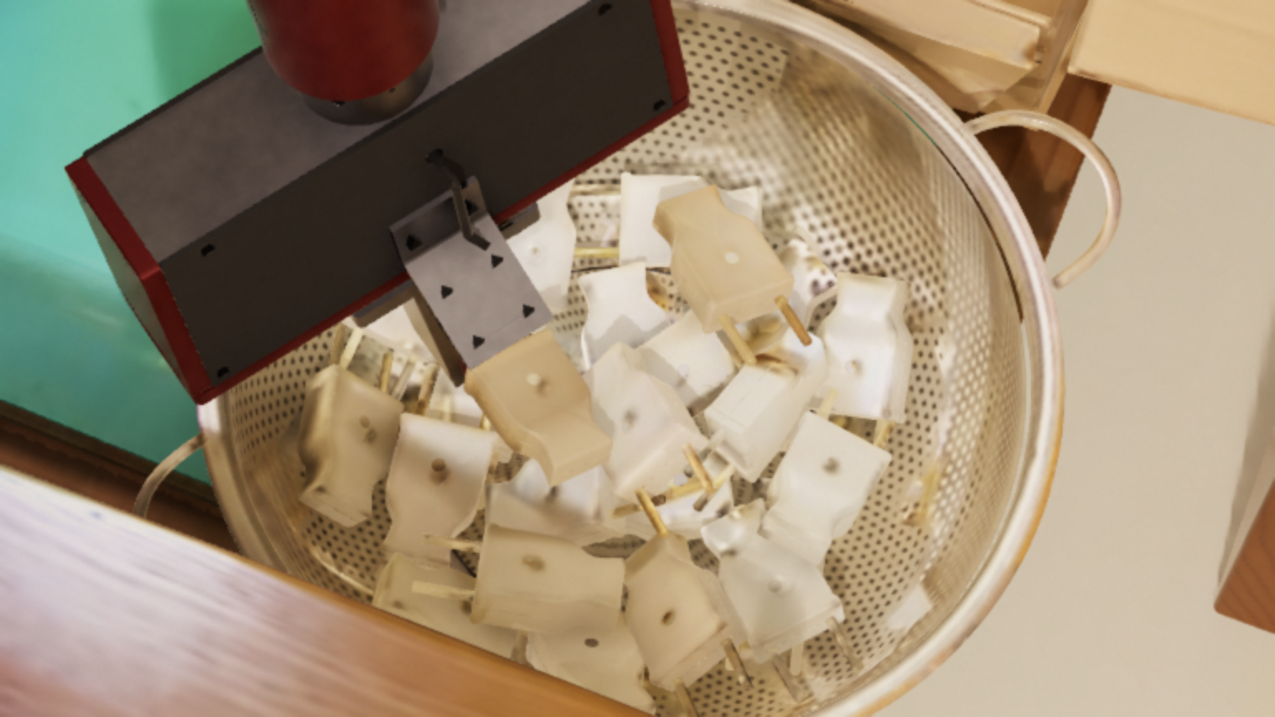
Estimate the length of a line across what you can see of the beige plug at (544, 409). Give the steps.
Actual size ≈ 2.9 cm
Edges: (498, 434), (587, 387)
Size in pixels = sqrt((587 - 498)^2 + (434 - 387)^2) = 101 px
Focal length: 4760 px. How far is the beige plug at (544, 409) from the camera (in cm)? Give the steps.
Distance = focal length * actual size / size in pixels = 4760 * 2.9 / 101 = 136.7 cm
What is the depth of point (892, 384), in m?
1.410
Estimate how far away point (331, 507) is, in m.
1.388
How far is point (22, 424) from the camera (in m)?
1.430
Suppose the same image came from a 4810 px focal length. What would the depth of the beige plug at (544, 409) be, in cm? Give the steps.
Distance = focal length * actual size / size in pixels = 4810 * 2.9 / 101 = 138.1 cm
